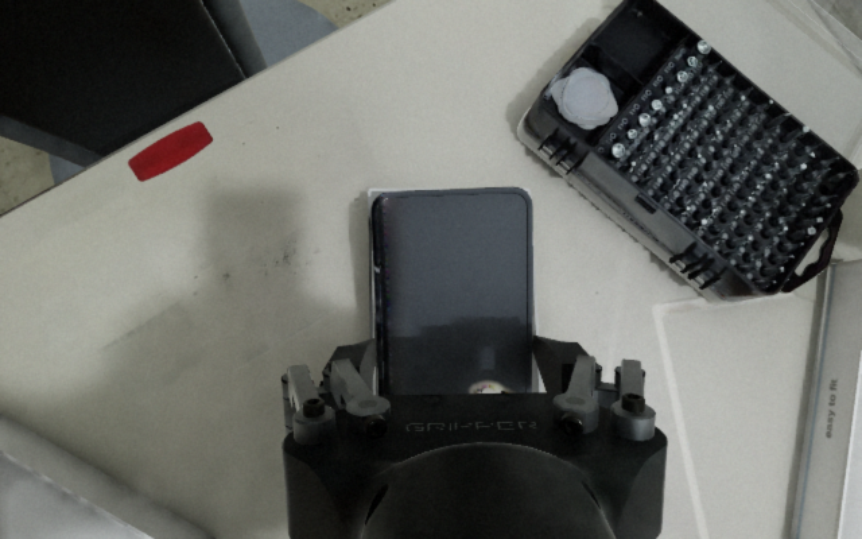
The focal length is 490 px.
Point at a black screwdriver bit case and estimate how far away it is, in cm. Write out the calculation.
Pixel: (730, 128)
Edge pixels: (610, 14), (840, 207)
Apparent size = √((840 - 610)² + (207 - 14)²) = 300 px
Actual size ≈ 16.1 cm
Distance from the camera = focal length · actual size / apparent size = 490 · 16.1 / 300 = 26.3 cm
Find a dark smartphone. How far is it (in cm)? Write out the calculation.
Pixel: (447, 303)
Edge pixels: (374, 292), (533, 289)
Apparent size = √((533 - 374)² + (292 - 289)²) = 159 px
Actual size ≈ 7.2 cm
Distance from the camera = focal length · actual size / apparent size = 490 · 7.2 / 159 = 22.2 cm
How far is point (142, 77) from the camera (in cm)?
36.8
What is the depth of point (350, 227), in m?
0.274
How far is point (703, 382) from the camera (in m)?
0.277
